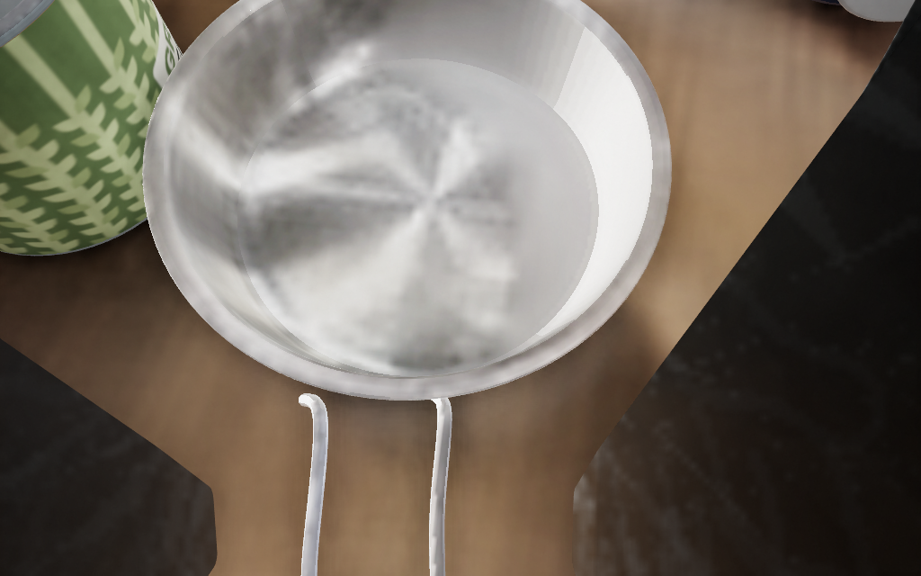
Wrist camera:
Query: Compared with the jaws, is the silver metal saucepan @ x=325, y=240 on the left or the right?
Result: Pretty sure it's left.
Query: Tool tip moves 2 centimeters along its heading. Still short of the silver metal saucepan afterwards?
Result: yep
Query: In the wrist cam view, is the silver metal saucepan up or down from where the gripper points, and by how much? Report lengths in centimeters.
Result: Nudge it 3.7 centimeters up.
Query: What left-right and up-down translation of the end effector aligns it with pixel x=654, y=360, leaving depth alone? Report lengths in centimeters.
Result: 5.0 centimeters to the right and 1.3 centimeters up should do it.
